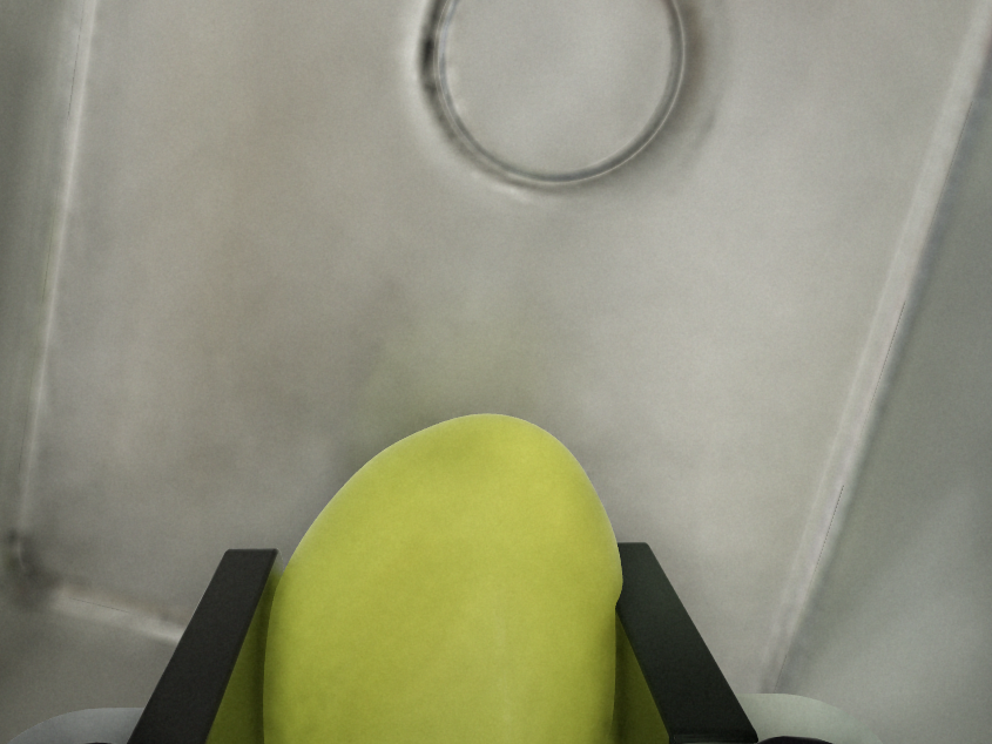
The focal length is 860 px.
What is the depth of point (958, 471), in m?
0.12
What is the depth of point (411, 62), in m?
0.13
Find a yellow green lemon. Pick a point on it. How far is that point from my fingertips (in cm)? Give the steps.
Where the fingertips would meet: at (434, 625), depth ≈ 10.5 cm
Yellow green lemon: at (411, 604), depth ≈ 7.9 cm
Ahead = object depth - fingertip depth = 7.9 - 10.5 = -2.6 cm
Right of the fingertips ≈ -0.2 cm
Down from the fingertips ≈ -1.0 cm
Total distance = √(ahead² + right² + down²) = √((-2.6)² + (-0.2)² + (-1.0)²) = 2.8 cm
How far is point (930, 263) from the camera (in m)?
0.13
